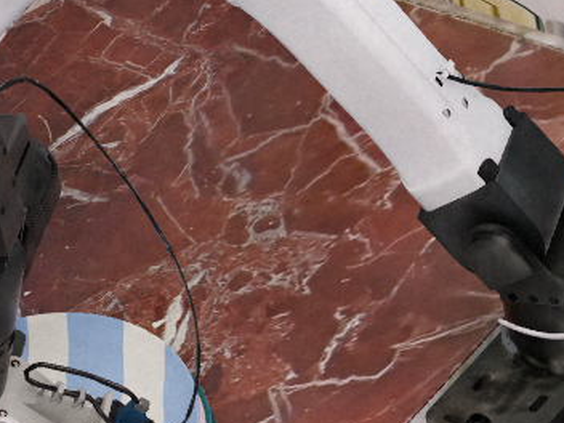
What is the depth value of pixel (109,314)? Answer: Approximately 6.4 ft
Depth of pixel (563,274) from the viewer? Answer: Approximately 5.8 ft
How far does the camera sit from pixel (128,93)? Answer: Approximately 6.9 ft
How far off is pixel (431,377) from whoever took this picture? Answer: Approximately 6.1 ft
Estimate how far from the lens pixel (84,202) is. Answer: Approximately 6.7 ft
